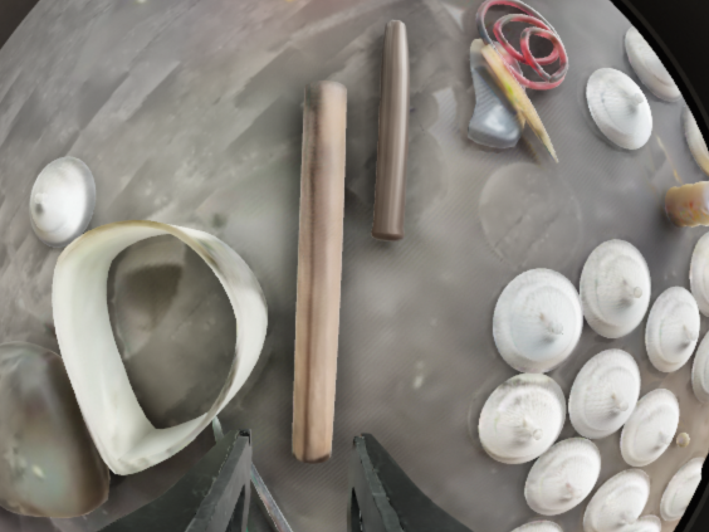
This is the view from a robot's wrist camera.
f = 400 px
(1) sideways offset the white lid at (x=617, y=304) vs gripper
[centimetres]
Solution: Right 9.1 centimeters
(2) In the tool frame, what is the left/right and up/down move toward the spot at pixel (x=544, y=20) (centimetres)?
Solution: Right 7.5 centimeters, then up 11.9 centimeters
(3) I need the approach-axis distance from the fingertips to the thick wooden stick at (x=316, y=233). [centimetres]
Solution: 2.2 centimeters
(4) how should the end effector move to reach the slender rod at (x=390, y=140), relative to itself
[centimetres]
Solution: Right 2.2 centimeters, then up 7.3 centimeters, then forward 3.1 centimeters
